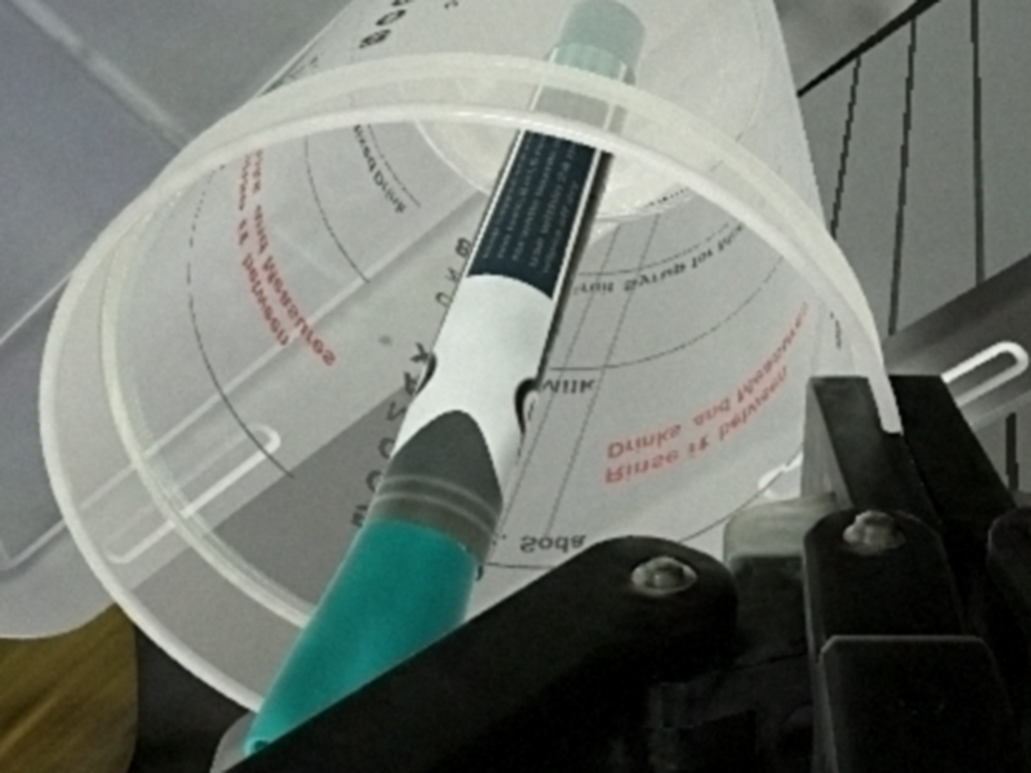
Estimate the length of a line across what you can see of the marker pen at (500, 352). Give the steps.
Actual size ≈ 1.5 cm
Opposite edges: (438, 332), (547, 368)
Size in the image = sqrt((547 - 438)^2 + (368 - 332)^2) = 115 px
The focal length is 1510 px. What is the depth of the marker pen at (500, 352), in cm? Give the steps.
Depth = focal length * actual size / size in the image = 1510 * 1.5 / 115 = 19.7 cm
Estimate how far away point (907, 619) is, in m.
0.114
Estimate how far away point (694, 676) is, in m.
0.117
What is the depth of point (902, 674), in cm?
10.0
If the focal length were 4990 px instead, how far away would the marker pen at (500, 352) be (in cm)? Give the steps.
Depth = focal length * actual size / size in the image = 4990 * 1.5 / 115 = 65.1 cm
